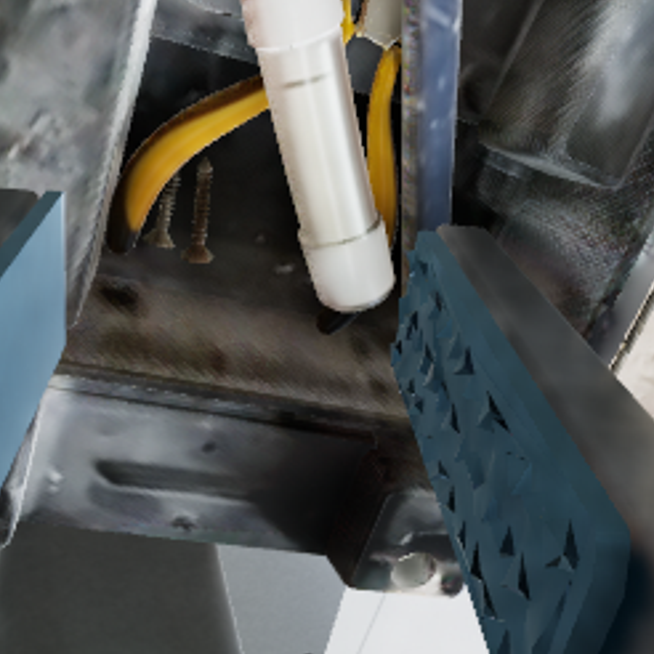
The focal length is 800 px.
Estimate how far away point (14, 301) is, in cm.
7.3
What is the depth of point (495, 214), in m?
0.227
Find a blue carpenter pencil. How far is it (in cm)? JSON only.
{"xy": [426, 160], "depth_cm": 19.3}
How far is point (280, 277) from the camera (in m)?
0.226
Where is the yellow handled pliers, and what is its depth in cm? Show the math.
Location: (139, 190)
Edges: (106, 228), (251, 77)
Size in the image = √((251 − 106)² + (228 − 77)²) = 209 px
Real size ≈ 5.1 cm
Distance = focal length × real size ÷ size in the image = 800 × 5.1 ÷ 209 = 19.5 cm
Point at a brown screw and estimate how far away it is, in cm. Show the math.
Location: (206, 256)
Edges: (196, 173), (196, 263)
Size in the image = 263 − 173 = 90 px
Real size ≈ 2.4 cm
Distance = focal length × real size ÷ size in the image = 800 × 2.4 ÷ 90 = 21.3 cm
